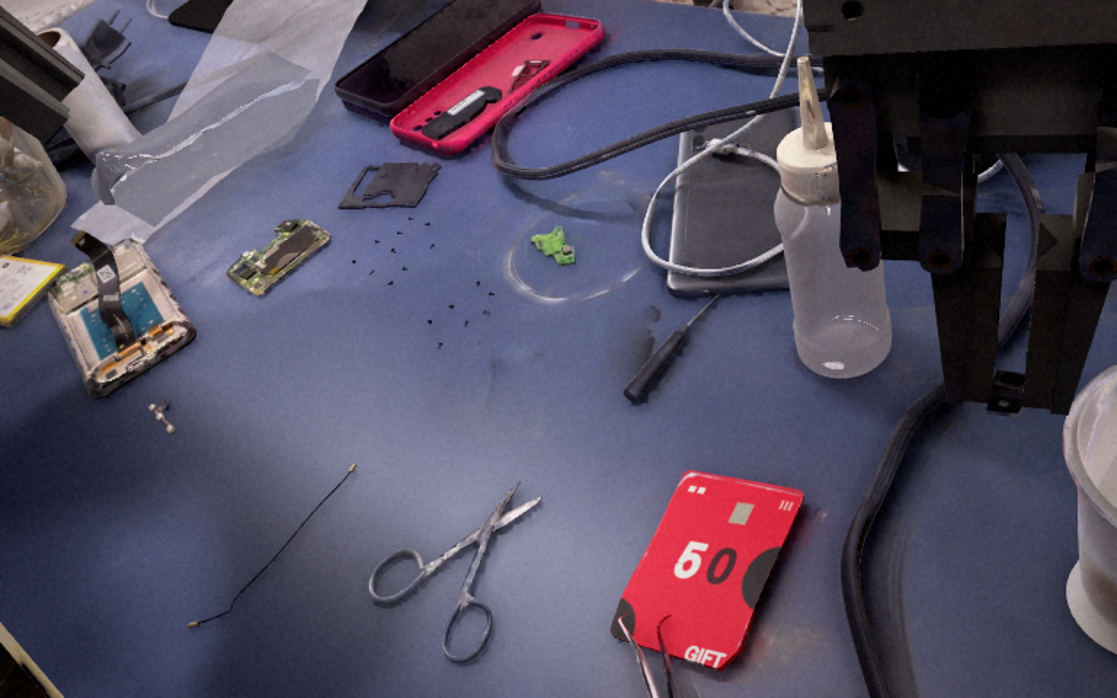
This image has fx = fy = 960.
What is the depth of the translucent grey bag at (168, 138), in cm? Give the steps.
Actual size ~ 17.6 cm
Edges: (92, 187), (290, 61)
Apparent size = sqrt((290 - 92)**2 + (187 - 61)**2) = 235 px
Distance from the camera = focal length * actual size / apparent size = 960 * 17.6 / 235 = 71.9 cm
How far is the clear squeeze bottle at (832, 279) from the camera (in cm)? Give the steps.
Actual size ~ 3.9 cm
Edges: (789, 287), (884, 271)
Apparent size = sqrt((884 - 789)**2 + (287 - 271)**2) = 96 px
Distance from the camera = focal length * actual size / apparent size = 960 * 3.9 / 96 = 39.0 cm
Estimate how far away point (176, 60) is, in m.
0.917
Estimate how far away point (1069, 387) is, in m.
0.266
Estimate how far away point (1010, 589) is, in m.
0.356
